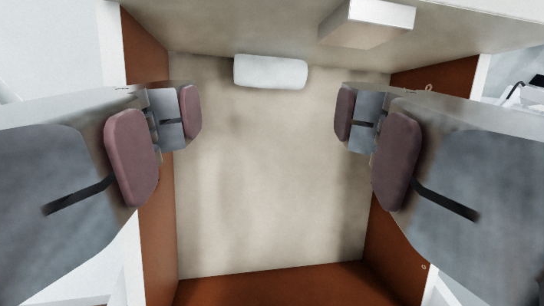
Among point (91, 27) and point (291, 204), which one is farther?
point (91, 27)

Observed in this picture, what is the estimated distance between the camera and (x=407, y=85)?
254 millimetres

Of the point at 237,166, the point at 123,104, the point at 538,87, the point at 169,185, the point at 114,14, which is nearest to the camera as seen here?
the point at 123,104

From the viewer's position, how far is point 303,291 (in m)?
0.270

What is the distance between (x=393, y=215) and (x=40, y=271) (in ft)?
0.301

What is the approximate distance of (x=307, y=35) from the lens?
6.23 inches

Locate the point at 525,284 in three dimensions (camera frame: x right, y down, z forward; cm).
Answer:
(4.8, 2.5, 3.9)

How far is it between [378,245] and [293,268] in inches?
5.12

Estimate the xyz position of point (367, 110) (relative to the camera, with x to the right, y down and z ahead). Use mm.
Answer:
(48, -21, 102)

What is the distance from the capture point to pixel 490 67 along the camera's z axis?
0.771m

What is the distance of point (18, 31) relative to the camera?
47.8 cm

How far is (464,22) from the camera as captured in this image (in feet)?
0.409

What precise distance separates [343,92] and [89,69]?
0.705 m

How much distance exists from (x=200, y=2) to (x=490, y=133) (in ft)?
0.459

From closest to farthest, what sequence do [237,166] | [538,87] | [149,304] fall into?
[149,304], [237,166], [538,87]

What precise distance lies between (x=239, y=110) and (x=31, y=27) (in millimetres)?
620

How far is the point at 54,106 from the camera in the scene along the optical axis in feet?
0.177

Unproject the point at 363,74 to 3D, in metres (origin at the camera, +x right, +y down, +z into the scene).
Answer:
(0.122, -0.104, 0.272)

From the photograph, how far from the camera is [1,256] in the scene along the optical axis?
0.039 metres

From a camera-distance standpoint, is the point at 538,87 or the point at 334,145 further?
the point at 538,87

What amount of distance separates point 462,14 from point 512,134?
126mm

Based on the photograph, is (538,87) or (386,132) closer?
(386,132)

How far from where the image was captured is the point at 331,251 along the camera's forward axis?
1.054 feet
